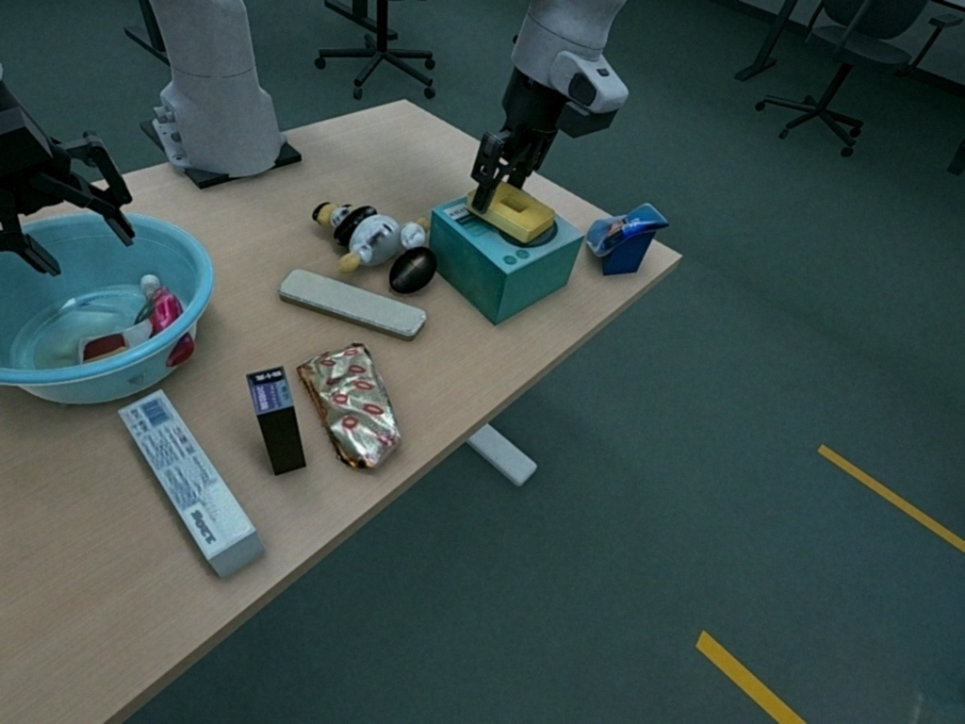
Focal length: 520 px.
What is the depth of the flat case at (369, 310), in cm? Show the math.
Physical span ≈ 18.8 cm
Edges: (281, 281), (422, 328)
Span in pixels = √((422 - 281)² + (328 - 281)²) = 149 px
Distance from the camera = focal length · physical span / span in pixels = 520 · 18.8 / 149 = 65.6 cm
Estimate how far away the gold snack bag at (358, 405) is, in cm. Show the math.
Physical span ≈ 7.5 cm
Edges: (322, 423), (387, 391)
Span in pixels = √((387 - 322)² + (423 - 391)²) = 72 px
Distance from the camera = focal length · physical span / span in pixels = 520 · 7.5 / 72 = 54.2 cm
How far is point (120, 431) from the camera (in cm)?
51.9
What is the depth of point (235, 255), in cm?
70.5
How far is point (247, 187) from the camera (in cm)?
80.7
